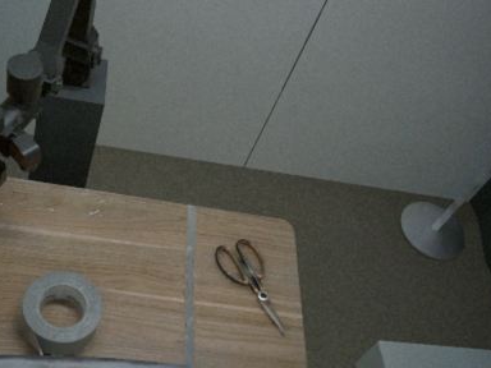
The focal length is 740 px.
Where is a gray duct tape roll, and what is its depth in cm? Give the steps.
Position in the image: (38, 334)
Edge pixels: (20, 313), (101, 313)
Size in pixels = 101 - 20 = 81 px
Physical size ~ 13.4 cm
Distance from the camera = focal length * physical size / size in pixels = 740 * 13.4 / 81 = 122.4 cm
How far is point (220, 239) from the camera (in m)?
1.448
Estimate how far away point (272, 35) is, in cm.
225.4
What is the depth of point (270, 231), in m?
1.489
